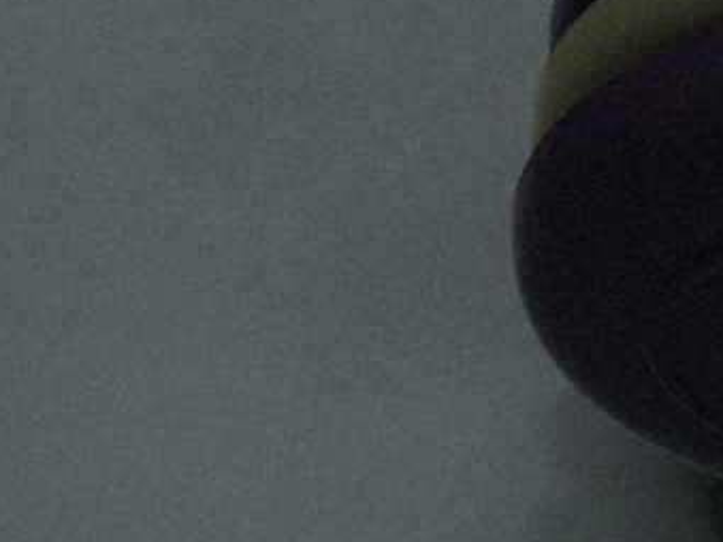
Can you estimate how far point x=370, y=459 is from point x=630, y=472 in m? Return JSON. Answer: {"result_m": 0.082}
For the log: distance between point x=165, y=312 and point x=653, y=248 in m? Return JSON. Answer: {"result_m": 0.245}
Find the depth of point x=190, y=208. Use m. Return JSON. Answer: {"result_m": 0.623}
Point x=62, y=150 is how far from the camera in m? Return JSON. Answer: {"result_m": 0.656}
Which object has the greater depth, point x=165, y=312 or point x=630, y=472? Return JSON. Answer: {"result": "point x=165, y=312"}
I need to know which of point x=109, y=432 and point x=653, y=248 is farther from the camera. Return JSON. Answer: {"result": "point x=109, y=432"}
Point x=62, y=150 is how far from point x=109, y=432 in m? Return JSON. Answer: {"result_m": 0.139}
